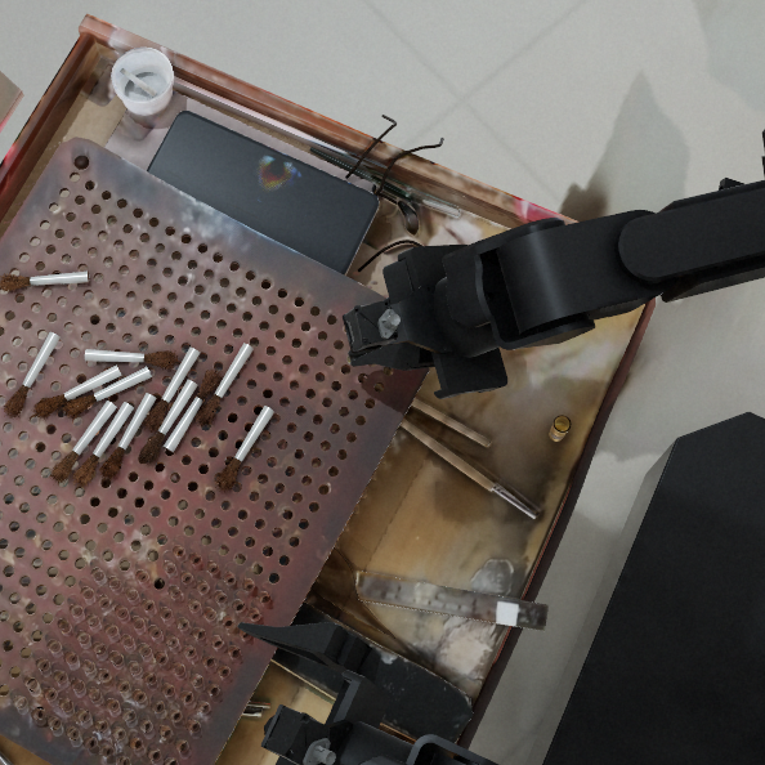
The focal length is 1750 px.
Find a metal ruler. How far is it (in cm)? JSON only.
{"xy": [483, 608], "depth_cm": 127.7}
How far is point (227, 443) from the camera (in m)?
1.25
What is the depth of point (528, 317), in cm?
111.4
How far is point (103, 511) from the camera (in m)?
1.23
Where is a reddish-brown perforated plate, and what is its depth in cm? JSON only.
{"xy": [98, 679], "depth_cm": 119.1}
